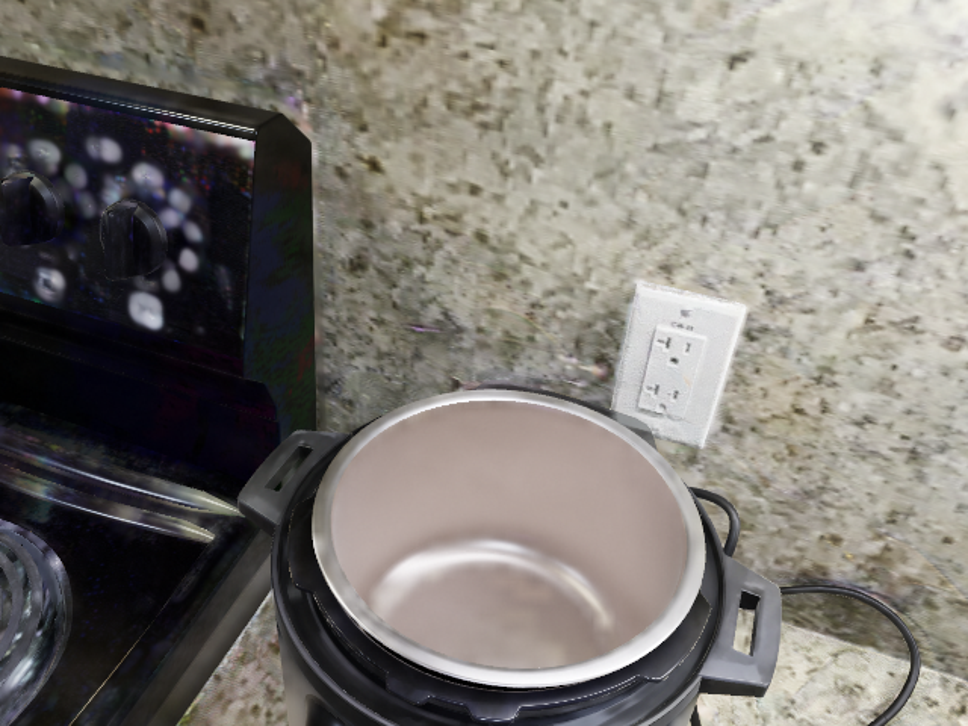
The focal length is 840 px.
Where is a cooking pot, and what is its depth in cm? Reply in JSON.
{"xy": [449, 490], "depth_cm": 53.9}
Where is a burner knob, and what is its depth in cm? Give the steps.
Location: (132, 248)
Opposite edges: (128, 199), (138, 275)
Size in pixels = √((138 - 128)² + (275 - 199)²) = 77 px
Actual size ≈ 4.4 cm
Distance from the camera = focal length × actual size / size in pixels = 840 × 4.4 / 77 = 48.0 cm
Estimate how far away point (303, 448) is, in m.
0.490
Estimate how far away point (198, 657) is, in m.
0.561
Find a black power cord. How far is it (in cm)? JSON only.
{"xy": [908, 639], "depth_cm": 59.0}
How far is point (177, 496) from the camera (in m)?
0.609
